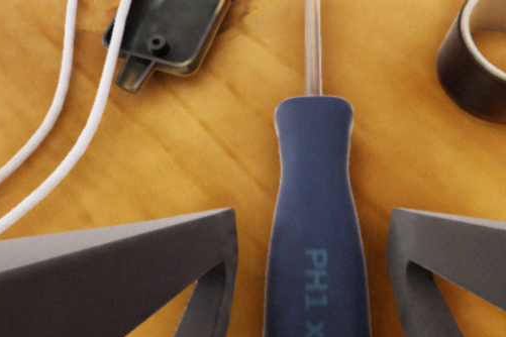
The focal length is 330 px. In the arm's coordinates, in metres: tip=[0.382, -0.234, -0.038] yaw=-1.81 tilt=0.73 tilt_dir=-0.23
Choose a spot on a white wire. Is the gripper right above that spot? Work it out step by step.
White wire: pixel (18, 156)
Spot straight below the gripper: (310, 243)
Error right in the picture: about -0.090 m
Error up in the picture: about 0.026 m
Picture right, in the arm's axes = (cos(yaw), sin(yaw)) = (cos(-1.81), sin(-1.81)) = (-0.237, -0.972)
Picture up, in the arm's axes = (-sin(yaw), cos(yaw)) = (0.972, -0.237)
Move = error right * picture right + error up * picture up = -0.090 * (-0.237, -0.972) + 0.026 * (0.972, -0.237) = (0.047, 0.081) m
Target = tip + move = (0.382, -0.234) + (0.047, 0.081) = (0.429, -0.153) m
Length of the move = sqrt(0.047^2 + 0.081^2) = 0.094 m
Lined up (within 0.02 m)? 0.094 >= 0.02, so no
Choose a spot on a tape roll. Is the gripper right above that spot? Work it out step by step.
Tape roll: pixel (502, 104)
Spot straight below the gripper: (310, 243)
Error right in the picture: about 0.058 m
Error up in the picture: about 0.041 m
Picture right, in the arm's axes = (cos(yaw), sin(yaw)) = (cos(-1.81), sin(-1.81)) = (-0.237, -0.972)
Picture up, in the arm's axes = (-sin(yaw), cos(yaw)) = (0.972, -0.237)
Move = error right * picture right + error up * picture up = 0.058 * (-0.237, -0.972) + 0.041 * (0.972, -0.237) = (0.026, -0.066) m
Target = tip + move = (0.382, -0.234) + (0.026, -0.066) = (0.408, -0.300) m
Length of the move = sqrt(0.026^2 + (-0.066)^2) = 0.071 m
Lined up (within 0.02 m)? 0.071 >= 0.02, so no
